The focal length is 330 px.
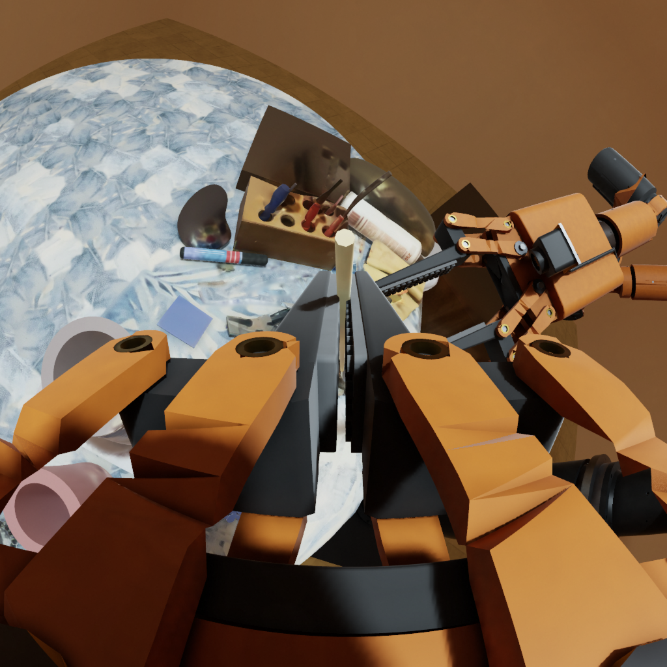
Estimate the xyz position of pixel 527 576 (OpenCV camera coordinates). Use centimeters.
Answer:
(1.0, 1.3, 1.2)

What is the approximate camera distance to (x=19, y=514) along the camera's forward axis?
0.14 m

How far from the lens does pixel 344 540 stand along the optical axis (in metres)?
0.74

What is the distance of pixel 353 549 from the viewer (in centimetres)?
74.6

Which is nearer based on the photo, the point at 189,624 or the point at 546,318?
the point at 189,624

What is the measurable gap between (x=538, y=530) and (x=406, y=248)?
63.9 centimetres

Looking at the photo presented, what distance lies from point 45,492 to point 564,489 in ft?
1.27

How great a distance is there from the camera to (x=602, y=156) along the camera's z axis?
0.23 metres

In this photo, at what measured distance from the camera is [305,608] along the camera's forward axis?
1.5 cm

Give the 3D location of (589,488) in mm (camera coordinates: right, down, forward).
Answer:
(348, 212, 312)

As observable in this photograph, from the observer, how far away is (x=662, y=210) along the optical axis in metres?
0.19

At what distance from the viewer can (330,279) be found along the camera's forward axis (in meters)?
0.10

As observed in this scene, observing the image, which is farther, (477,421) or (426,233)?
(426,233)

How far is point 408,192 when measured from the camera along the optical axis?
72.3 cm

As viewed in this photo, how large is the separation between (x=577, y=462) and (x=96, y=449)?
26.78 inches

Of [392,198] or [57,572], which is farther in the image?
[392,198]

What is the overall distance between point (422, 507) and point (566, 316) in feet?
0.67
